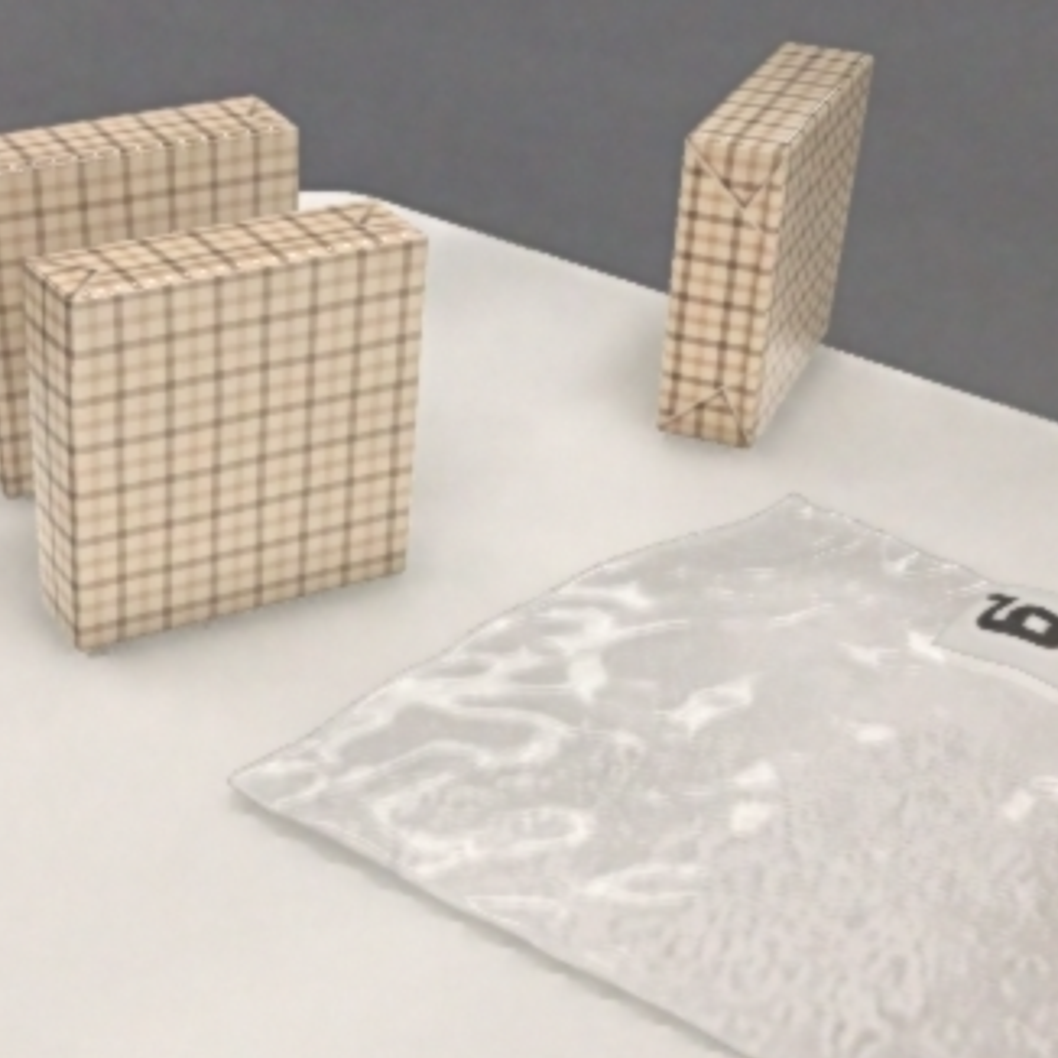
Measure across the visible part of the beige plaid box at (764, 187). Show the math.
Real size ~ 13.5 cm
Edges: (720, 444), (790, 42)
Apparent size = sqrt((790 - 720)**2 + (444 - 42)**2) = 408 px
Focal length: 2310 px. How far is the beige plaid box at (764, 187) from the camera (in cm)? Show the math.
Depth = focal length * real size / apparent size = 2310 * 13.5 / 408 = 76.4 cm
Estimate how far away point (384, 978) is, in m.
0.509
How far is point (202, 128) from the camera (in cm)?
67.8
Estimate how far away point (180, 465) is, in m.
0.604
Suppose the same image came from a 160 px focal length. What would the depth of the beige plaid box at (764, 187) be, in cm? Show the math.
Depth = focal length * real size / apparent size = 160 * 13.5 / 408 = 5.3 cm
